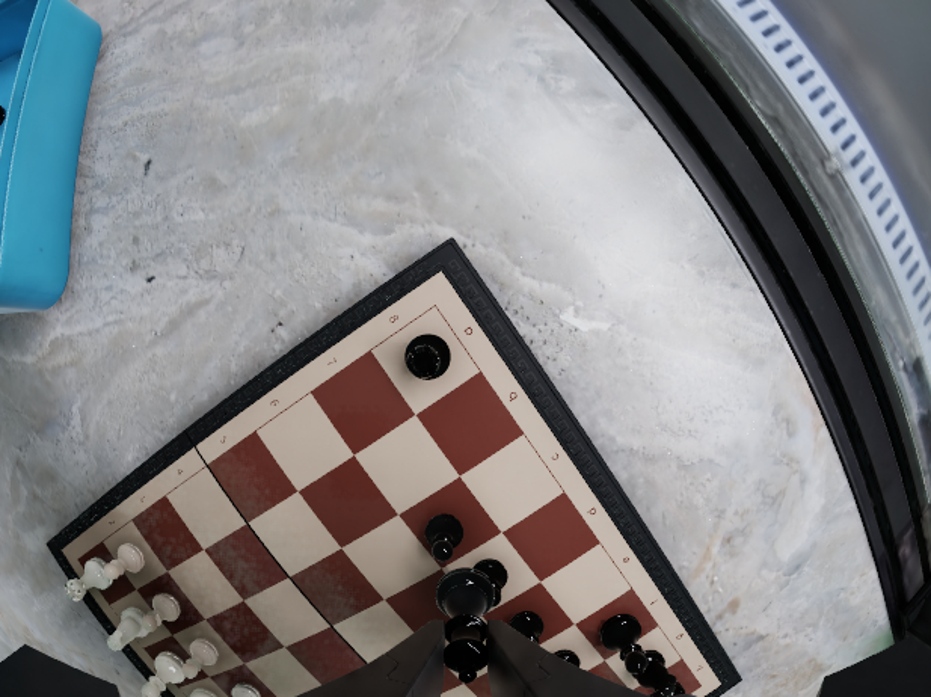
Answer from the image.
| the white chess bishop at (169, 660) left-right relation to gripper | left |
| TCP approach offset of the white chess bishop at (169, 660) | 6 cm |
